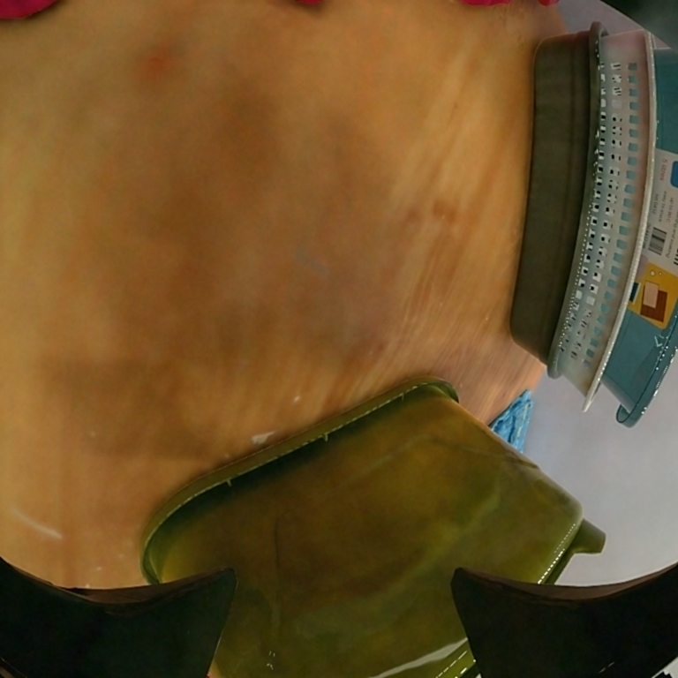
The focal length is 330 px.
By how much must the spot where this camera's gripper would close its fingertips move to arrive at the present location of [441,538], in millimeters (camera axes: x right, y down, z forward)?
(47, 9, 32)

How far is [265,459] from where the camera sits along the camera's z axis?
6.36 inches

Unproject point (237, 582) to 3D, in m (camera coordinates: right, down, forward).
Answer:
(-0.041, 0.097, 0.104)

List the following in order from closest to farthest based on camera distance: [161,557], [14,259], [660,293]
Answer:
[14,259] < [161,557] < [660,293]

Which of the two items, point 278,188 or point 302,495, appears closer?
point 278,188

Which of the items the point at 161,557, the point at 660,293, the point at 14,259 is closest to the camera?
the point at 14,259

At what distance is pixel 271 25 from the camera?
85mm

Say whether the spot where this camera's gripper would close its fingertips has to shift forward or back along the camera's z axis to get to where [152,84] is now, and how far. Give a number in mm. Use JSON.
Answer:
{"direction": "back", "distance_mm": 27}

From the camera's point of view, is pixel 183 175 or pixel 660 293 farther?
pixel 660 293

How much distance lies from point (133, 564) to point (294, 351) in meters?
0.171

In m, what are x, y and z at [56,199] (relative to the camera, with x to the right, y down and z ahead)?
(-0.091, -0.045, 0.073)

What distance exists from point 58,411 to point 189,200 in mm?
97

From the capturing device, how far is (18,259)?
0.071 meters

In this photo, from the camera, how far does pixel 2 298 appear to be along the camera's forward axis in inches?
2.80

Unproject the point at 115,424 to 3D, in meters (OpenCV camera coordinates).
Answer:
(-0.094, 0.036, 0.115)

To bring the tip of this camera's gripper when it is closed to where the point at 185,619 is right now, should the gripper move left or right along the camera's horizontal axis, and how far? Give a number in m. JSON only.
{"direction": "left", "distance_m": 0.044}

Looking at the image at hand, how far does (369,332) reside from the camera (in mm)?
184

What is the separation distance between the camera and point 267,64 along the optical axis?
93 millimetres

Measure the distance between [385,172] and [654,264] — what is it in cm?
20.6

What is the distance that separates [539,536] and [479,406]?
0.222 meters

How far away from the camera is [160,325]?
11.4 cm

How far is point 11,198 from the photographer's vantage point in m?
0.062

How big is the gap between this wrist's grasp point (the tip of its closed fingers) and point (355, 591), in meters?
0.024

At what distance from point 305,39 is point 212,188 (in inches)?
2.93

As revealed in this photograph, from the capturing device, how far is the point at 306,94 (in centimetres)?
10.8

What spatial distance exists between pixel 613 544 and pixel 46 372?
686 mm

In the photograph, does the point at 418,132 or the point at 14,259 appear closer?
the point at 14,259
